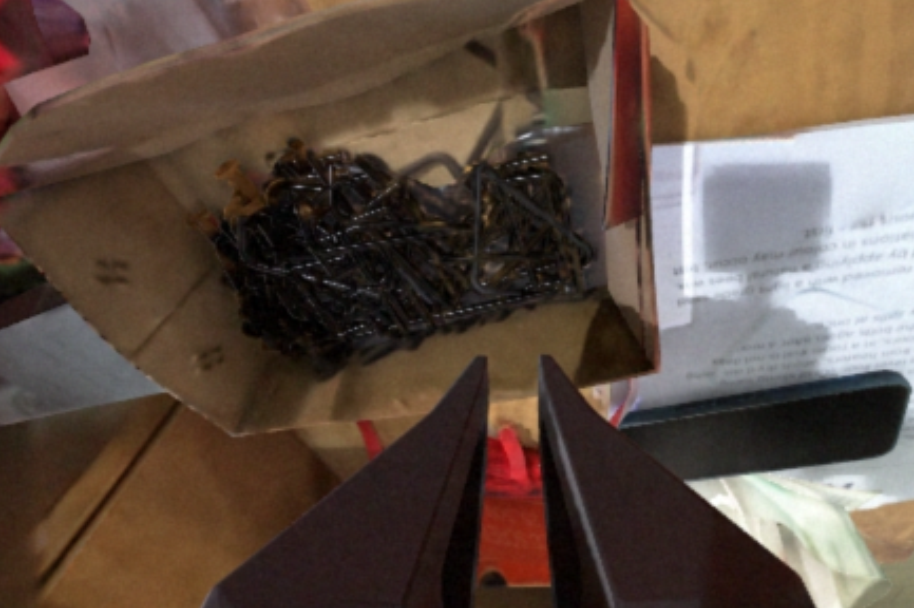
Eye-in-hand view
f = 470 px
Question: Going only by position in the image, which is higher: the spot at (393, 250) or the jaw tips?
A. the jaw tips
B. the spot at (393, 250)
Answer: B.

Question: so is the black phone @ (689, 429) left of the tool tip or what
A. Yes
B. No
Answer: B.

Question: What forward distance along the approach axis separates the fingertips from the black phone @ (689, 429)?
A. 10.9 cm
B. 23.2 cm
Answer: A.

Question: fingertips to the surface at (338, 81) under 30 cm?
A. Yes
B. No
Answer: A.

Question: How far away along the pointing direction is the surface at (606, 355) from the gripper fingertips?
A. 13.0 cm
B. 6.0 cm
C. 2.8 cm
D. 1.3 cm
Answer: B.

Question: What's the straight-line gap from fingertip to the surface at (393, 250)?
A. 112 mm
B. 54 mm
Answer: A.

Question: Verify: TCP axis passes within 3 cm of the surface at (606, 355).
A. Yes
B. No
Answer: B.

